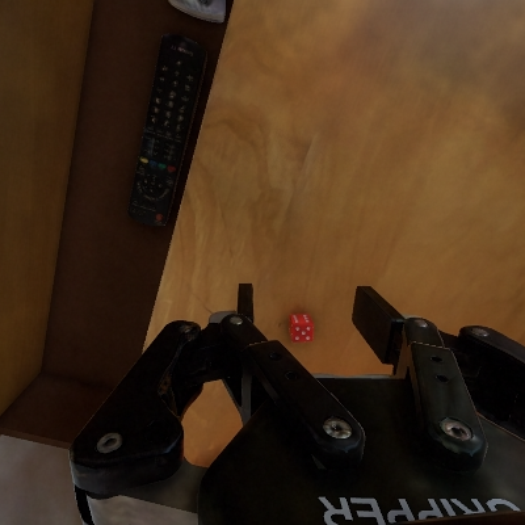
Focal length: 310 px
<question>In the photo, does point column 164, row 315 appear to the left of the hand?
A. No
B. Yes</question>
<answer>B.</answer>
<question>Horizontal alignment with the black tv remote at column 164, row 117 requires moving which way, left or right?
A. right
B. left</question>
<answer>B.</answer>
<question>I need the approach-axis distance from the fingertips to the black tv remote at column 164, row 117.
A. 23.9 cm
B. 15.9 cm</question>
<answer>A.</answer>
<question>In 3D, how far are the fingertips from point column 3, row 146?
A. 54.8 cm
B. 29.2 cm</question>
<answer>B.</answer>
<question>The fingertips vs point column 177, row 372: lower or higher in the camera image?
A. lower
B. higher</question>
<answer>B.</answer>
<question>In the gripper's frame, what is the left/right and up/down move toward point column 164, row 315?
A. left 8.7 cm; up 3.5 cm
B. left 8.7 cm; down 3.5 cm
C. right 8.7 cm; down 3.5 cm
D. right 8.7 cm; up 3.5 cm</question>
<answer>B.</answer>
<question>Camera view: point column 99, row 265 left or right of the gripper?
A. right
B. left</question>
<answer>B.</answer>
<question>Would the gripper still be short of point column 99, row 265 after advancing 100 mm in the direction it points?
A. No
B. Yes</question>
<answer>B.</answer>
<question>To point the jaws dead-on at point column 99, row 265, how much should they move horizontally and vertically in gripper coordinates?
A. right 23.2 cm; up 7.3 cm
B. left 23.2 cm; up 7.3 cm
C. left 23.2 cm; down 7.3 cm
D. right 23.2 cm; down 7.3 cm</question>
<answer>C.</answer>
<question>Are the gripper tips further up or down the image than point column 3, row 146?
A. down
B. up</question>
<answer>A.</answer>
